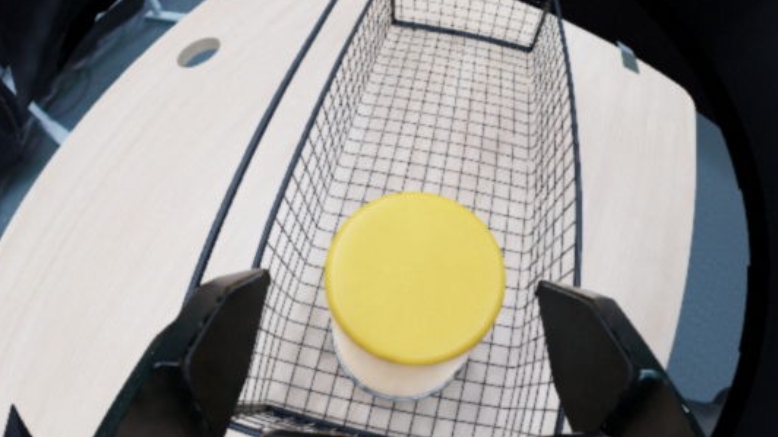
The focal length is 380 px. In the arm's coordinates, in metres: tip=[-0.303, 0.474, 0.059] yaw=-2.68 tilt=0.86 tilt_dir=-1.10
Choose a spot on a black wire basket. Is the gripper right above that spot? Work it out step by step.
Black wire basket: pixel (323, 424)
Going straight down, the gripper lands at: (408, 286)
Error right in the picture ≈ -0.041 m
Error up in the picture ≈ -0.054 m
Picture right, in the arm's axes = (cos(yaw), sin(yaw)) = (cos(-2.68), sin(-2.68)) = (-0.895, -0.445)
Picture up, in the arm's axes = (-sin(yaw), cos(yaw)) = (0.445, -0.895)
Move = error right × picture right + error up × picture up = -0.041 × (-0.895, -0.445) + (-0.054) × (0.445, -0.895) = (0.013, 0.067) m
Goal = tip + move = (-0.303, 0.474) + (0.013, 0.067) = (-0.290, 0.541) m
Length of the move = √(0.013² + 0.067²) = 0.068 m
Lined up (within 0.02 m)? 0.068 ≥ 0.02, so no
